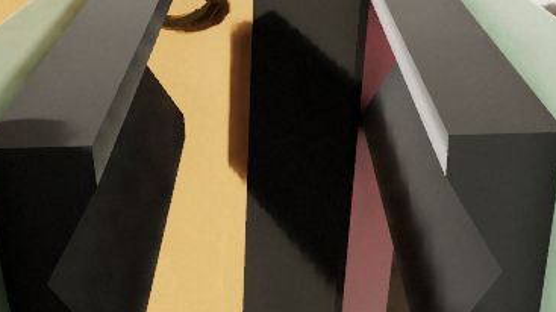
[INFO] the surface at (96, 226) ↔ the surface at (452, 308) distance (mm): 30
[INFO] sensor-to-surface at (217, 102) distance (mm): 123
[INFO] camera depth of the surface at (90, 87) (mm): 63
